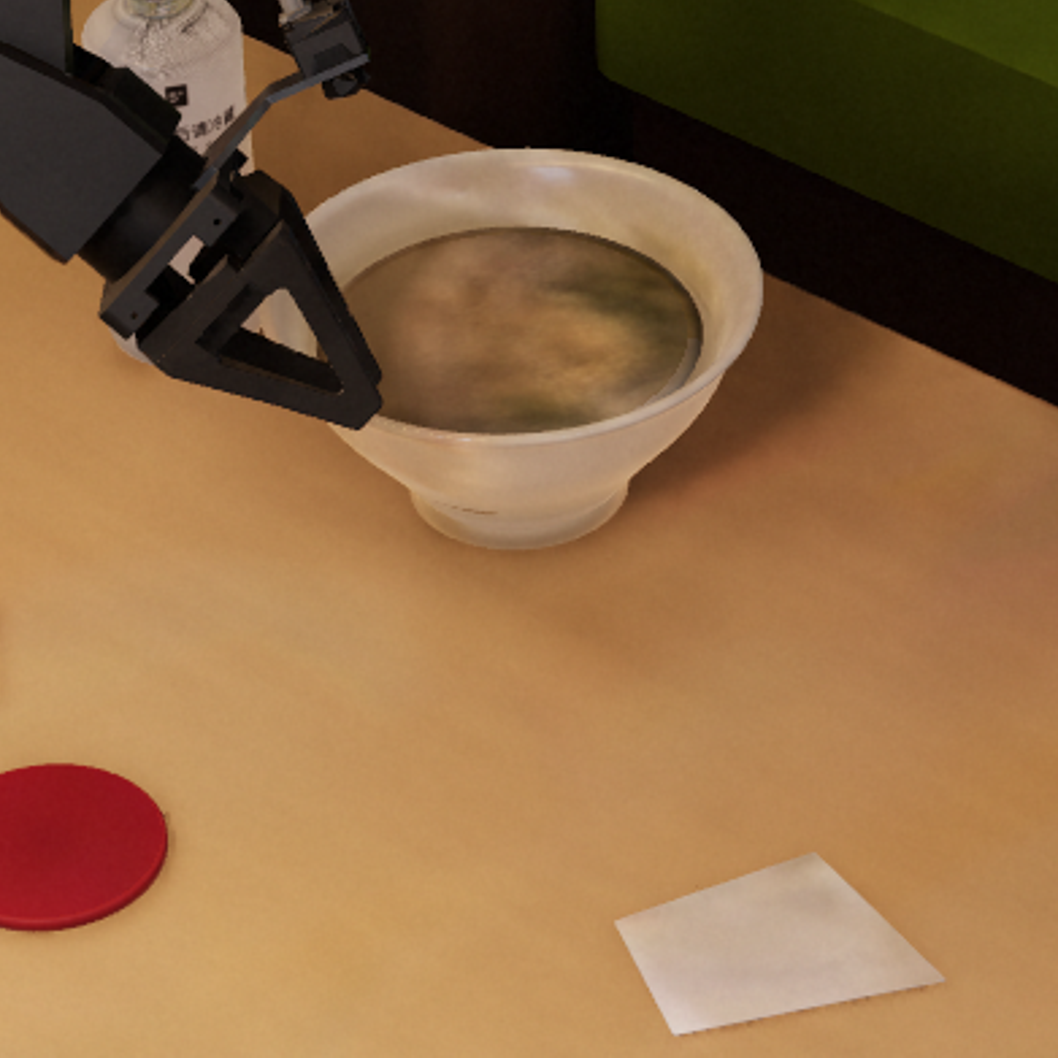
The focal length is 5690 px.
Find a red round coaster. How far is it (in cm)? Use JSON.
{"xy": [20, 859], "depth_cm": 210.6}
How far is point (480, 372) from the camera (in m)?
2.213
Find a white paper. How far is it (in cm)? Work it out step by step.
Pixel: (769, 926)
Edge pixels: (638, 966), (881, 916)
Span in the image = √((881 - 638)² + (966 - 916)²) = 248 px
True span ≈ 9.1 cm
Depth = focal length · true span / span in the image = 5690 · 9.1 / 248 = 208.8 cm
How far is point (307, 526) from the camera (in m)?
2.265
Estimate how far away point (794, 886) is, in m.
2.072
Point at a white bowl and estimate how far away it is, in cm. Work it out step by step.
Pixel: (520, 274)
Edge pixels: (521, 149), (568, 541)
Span in the image = √((568 - 521)² + (541 - 149)²) = 395 px
True span ≈ 16.7 cm
Depth = focal length · true span / span in the image = 5690 · 16.7 / 395 = 240.6 cm
